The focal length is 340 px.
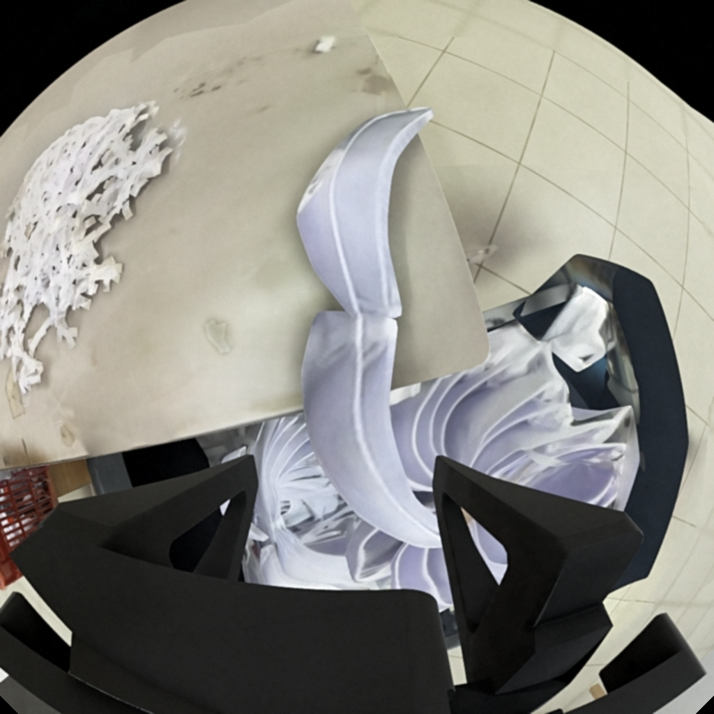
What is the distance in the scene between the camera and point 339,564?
0.35 meters

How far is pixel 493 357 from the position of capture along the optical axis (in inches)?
9.42

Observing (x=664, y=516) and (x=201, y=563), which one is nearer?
(x=201, y=563)

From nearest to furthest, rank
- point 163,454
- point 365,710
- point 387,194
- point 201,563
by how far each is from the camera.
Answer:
1. point 365,710
2. point 201,563
3. point 387,194
4. point 163,454

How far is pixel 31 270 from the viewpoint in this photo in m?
0.16

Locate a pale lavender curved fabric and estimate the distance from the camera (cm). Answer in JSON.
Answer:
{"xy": [346, 259], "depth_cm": 14.2}

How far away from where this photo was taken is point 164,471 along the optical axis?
0.38 meters

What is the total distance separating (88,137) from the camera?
156mm

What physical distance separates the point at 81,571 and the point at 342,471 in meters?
0.10

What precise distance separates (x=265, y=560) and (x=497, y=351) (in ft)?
1.13

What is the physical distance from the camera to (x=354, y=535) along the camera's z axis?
0.902 ft

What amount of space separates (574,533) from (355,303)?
0.12 m

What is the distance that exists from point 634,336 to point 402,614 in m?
0.30

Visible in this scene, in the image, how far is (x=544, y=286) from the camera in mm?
239

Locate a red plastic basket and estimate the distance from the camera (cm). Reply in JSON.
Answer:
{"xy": [53, 497], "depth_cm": 62.2}

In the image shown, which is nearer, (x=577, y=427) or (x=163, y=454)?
(x=577, y=427)

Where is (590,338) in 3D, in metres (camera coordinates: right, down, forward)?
(0.185, -0.015, 0.226)

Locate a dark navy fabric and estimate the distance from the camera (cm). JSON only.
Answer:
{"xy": [662, 448], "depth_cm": 20.1}

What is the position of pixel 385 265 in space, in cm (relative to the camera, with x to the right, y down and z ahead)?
(1.2, -3.8, 13.5)

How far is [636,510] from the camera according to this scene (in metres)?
0.23
